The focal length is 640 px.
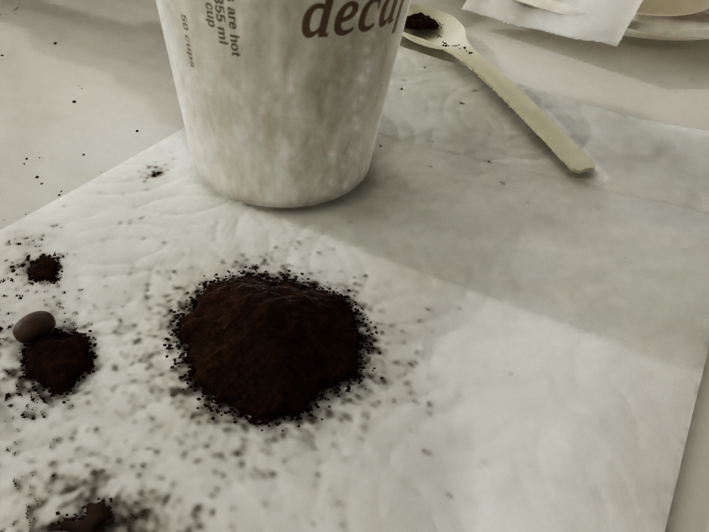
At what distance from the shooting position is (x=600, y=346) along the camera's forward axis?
0.161 m

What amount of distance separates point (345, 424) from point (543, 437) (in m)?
0.044

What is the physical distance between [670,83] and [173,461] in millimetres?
275

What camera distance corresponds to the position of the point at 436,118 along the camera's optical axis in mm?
246

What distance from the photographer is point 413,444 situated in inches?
5.38

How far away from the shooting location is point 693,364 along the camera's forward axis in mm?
157

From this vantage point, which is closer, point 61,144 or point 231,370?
point 231,370

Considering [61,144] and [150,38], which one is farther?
[150,38]

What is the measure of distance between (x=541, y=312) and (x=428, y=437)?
0.172 ft

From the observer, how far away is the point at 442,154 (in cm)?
22.7

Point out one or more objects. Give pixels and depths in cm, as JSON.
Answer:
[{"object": "cream utensil", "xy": [449, 33], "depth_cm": 30.4}, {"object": "coffee bean", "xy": [37, 319], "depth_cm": 14.6}]

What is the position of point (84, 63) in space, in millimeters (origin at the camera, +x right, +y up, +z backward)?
(-109, 82, -259)

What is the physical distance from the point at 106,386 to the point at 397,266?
0.267 feet

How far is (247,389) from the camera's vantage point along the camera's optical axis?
14.0 cm

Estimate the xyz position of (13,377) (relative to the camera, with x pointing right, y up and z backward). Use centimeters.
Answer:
(-7.5, -2.4, -14.1)

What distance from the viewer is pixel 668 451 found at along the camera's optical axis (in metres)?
0.138

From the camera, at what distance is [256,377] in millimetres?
140

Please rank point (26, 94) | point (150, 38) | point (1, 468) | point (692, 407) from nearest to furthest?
1. point (1, 468)
2. point (692, 407)
3. point (26, 94)
4. point (150, 38)
